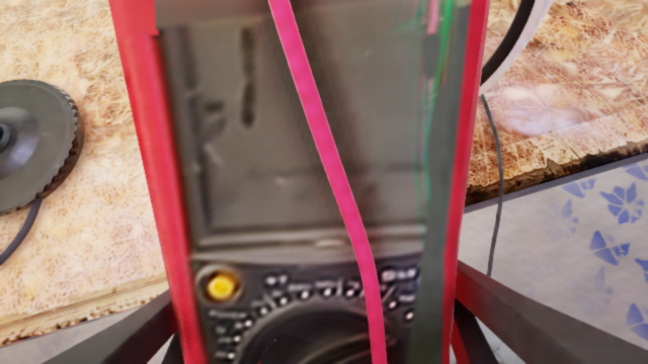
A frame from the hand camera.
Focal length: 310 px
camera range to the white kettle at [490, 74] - 236 mm
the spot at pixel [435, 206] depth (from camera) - 71 mm
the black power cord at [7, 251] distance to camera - 287 mm
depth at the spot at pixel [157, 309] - 78 mm
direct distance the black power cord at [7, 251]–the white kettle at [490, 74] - 446 mm
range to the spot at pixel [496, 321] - 74 mm
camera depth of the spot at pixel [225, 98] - 66 mm
